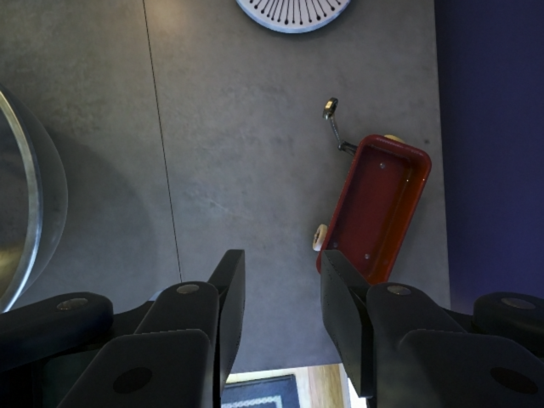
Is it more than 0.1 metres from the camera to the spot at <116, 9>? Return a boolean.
True

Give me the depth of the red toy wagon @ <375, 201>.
0.193 metres.

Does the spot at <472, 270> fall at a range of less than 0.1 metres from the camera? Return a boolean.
False

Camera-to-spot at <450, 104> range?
0.238 metres.

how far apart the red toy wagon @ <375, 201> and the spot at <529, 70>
0.118 metres.

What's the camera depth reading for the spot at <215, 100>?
0.214 metres.

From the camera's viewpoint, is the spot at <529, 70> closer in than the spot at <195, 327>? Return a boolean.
False

